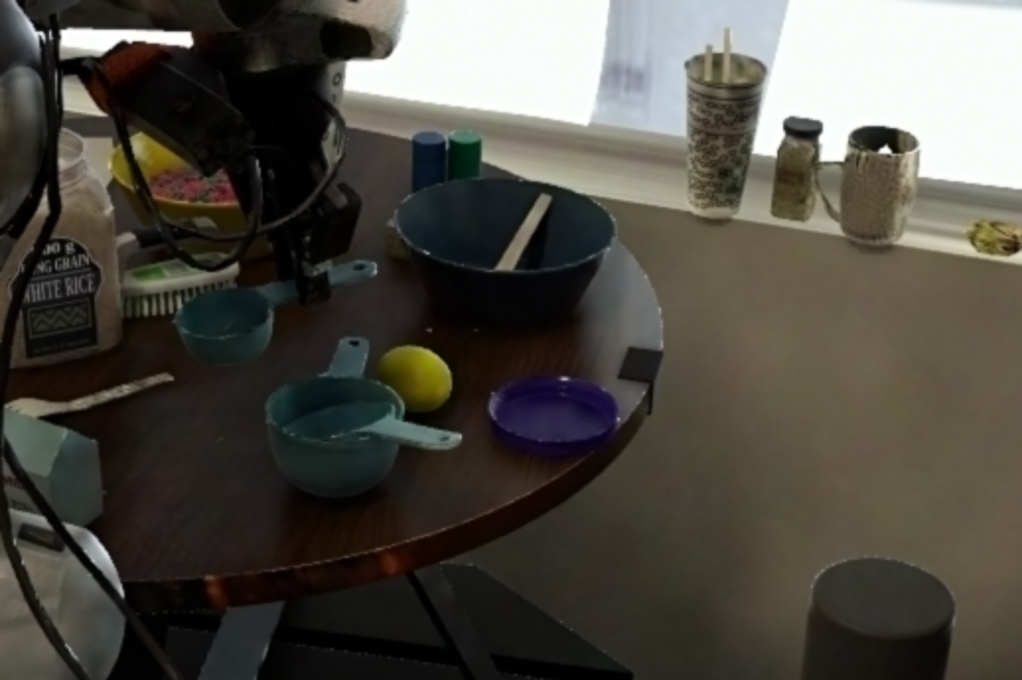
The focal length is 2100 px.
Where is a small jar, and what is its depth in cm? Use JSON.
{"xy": [788, 190], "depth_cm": 230.3}
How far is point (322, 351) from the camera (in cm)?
158.1
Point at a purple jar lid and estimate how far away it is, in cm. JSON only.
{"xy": [565, 405], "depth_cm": 153.2}
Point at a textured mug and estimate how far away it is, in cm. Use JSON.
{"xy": [869, 221], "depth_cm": 225.9}
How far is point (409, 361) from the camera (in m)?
1.489
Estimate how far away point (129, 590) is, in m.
1.315
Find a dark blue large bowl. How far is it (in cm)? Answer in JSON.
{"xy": [468, 284], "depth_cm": 158.7}
